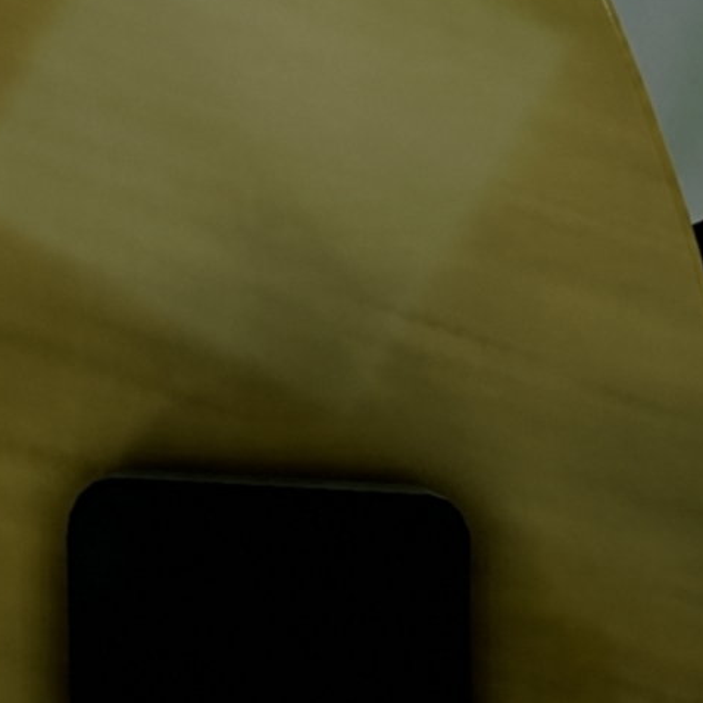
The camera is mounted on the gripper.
depth of point column 687, row 536
=> Depth: 0.116 metres.
the depth at point column 593, row 337?
=> 0.116 metres from the camera.
Depth of the black slim box located at column 319, row 697 from the viewer?
=> Looks like 0.096 metres.
